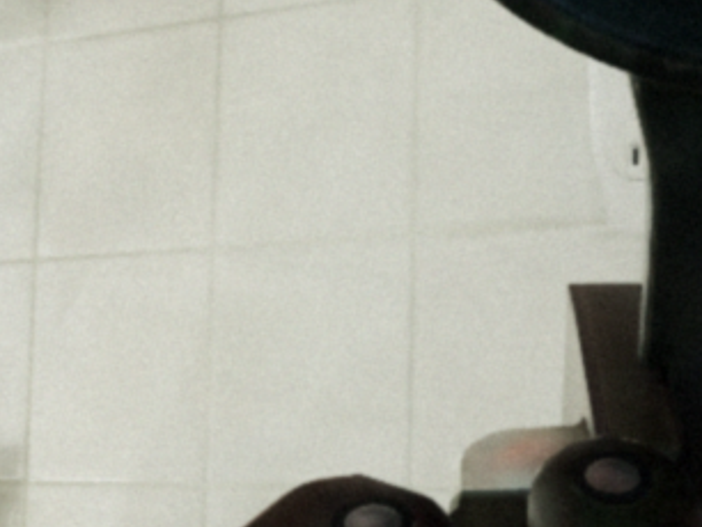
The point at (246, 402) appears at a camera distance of 80.0 cm.
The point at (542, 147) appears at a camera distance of 73.1 cm.
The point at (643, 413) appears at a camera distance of 14.3 cm.
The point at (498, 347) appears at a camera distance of 73.1 cm.
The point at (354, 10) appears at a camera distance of 79.3 cm.
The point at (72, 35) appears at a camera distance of 88.6 cm.
